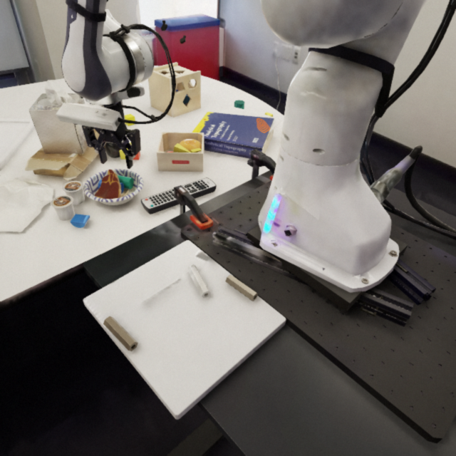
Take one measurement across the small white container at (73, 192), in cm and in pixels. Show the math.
Real size ≈ 6.0 cm
Edges: (72, 181), (74, 204)
Size in the image = √((74 - 72)² + (204 - 181)²) = 23 px
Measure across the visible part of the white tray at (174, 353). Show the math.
Real size ≈ 19.0 cm
Edges: (129, 361), (229, 272)
Size in the image = √((229 - 129)² + (361 - 272)²) = 134 px
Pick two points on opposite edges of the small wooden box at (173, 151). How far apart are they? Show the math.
Real size ≈ 13.3 cm
Edges: (156, 151), (203, 151)
Size in the image = 203 - 156 = 47 px
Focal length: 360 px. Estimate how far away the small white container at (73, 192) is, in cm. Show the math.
Distance from the camera = focal length × real size / size in the image = 360 × 6.0 / 23 = 93.9 cm
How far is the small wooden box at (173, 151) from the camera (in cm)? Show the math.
Distance from the camera = focal length × real size / size in the image = 360 × 13.3 / 47 = 101.9 cm
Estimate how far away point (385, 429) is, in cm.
40.4
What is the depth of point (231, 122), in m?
1.221
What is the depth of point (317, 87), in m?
0.426
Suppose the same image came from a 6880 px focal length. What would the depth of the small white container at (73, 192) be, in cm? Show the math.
Distance from the camera = focal length × real size / size in the image = 6880 × 6.0 / 23 = 1794.8 cm
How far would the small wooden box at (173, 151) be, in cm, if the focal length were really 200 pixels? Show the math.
Distance from the camera = focal length × real size / size in the image = 200 × 13.3 / 47 = 56.6 cm
